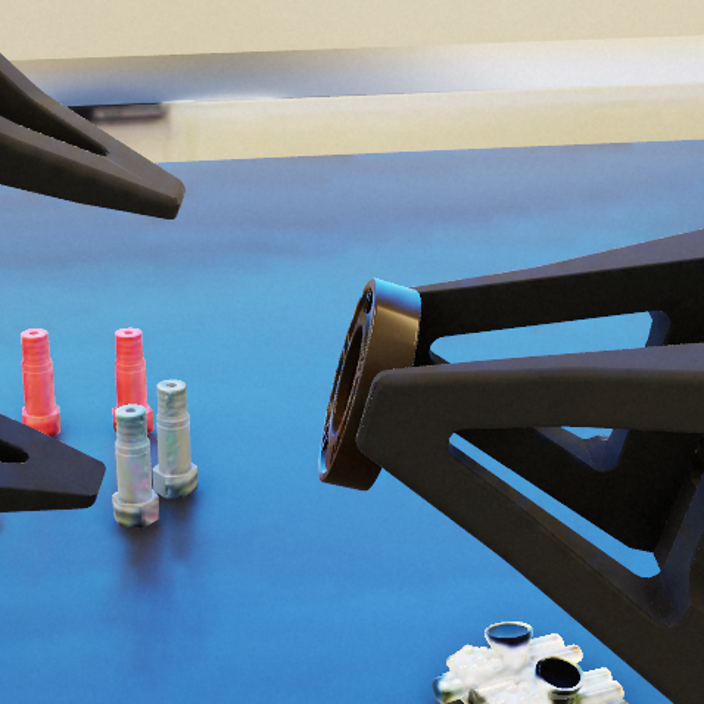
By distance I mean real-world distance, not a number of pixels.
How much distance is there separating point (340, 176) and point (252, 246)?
20.3 centimetres

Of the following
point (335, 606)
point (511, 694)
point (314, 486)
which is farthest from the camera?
point (314, 486)

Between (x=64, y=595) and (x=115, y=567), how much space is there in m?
0.029

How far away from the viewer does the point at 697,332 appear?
29.2cm

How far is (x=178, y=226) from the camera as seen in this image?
107.3 centimetres

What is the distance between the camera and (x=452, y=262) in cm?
99.6

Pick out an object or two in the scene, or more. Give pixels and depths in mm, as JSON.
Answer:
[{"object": "grey bolt", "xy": [137, 485], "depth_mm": 636}, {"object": "dark hubcap", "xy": [370, 351], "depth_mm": 253}, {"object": "white engine block", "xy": [523, 685], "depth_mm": 507}, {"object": "red bolt", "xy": [41, 411], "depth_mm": 725}]

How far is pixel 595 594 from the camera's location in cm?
25.1

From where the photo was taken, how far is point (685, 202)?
1.138 metres

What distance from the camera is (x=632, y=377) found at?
0.786 feet

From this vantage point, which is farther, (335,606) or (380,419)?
(335,606)

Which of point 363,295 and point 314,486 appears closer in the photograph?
point 363,295

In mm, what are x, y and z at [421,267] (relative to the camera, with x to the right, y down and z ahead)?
(47, -57, 987)

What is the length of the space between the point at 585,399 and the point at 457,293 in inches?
1.96

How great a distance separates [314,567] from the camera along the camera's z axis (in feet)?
2.007

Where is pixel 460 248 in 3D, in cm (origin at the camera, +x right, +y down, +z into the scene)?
(7.5, -7.2, 102.7)

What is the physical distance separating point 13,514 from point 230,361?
0.206 meters

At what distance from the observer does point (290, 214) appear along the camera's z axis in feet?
3.618
